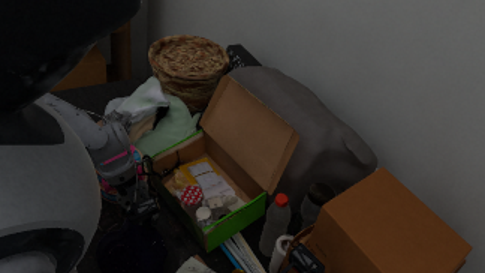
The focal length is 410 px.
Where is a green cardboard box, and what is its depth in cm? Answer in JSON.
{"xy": [232, 143], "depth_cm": 119.9}
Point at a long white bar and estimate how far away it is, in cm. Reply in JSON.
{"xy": [237, 237], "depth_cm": 113.5}
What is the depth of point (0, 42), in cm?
38.1
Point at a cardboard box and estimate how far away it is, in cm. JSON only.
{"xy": [386, 245], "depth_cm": 80.8}
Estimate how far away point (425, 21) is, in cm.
102.7
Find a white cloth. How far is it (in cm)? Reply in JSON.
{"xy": [148, 90], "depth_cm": 138.0}
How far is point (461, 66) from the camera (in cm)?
97.5
